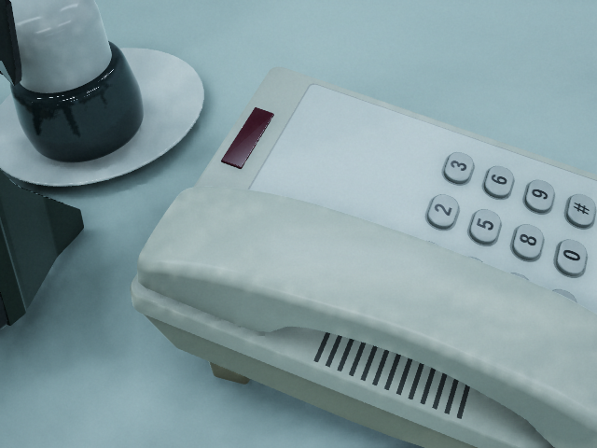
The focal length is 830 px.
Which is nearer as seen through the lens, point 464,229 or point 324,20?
point 464,229

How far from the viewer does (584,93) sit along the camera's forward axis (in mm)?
478

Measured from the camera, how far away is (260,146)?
373 millimetres

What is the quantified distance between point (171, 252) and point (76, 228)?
153 mm

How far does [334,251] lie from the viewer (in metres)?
0.297

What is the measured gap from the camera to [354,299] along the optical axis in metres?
0.285

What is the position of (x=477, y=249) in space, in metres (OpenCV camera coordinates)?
(0.075, 0.011, 0.349)

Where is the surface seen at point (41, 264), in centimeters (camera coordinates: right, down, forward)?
(-12.6, 2.0, 40.6)

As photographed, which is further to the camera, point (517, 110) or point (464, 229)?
point (517, 110)

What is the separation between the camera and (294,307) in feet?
0.949

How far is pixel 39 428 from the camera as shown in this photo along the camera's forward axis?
14.29 inches

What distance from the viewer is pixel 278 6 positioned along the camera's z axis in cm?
58.8

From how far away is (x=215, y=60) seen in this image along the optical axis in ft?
1.802

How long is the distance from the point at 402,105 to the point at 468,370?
24.3 cm

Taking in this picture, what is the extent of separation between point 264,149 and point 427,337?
0.131 metres

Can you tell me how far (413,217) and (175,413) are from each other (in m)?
0.133

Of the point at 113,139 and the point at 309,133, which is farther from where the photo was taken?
the point at 113,139
